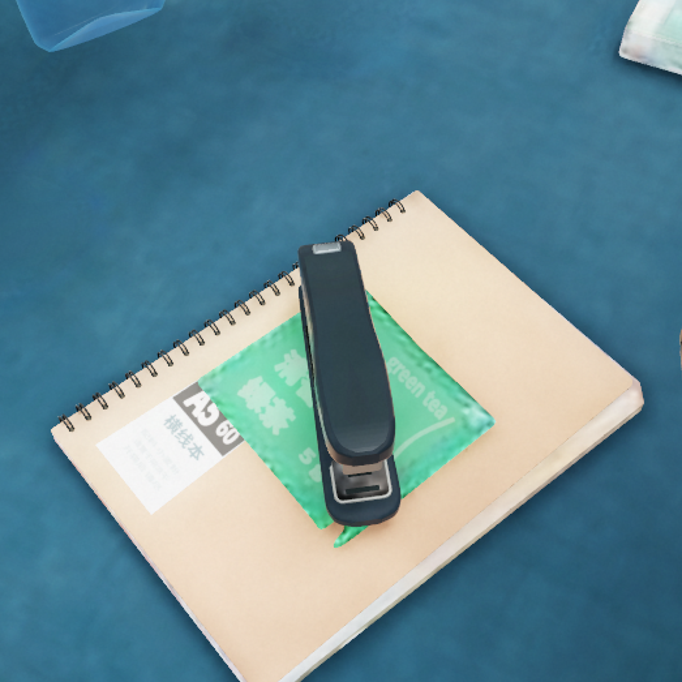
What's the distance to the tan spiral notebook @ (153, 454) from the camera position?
49.1cm
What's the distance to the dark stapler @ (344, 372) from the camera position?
45.0cm
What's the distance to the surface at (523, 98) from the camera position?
61.7cm
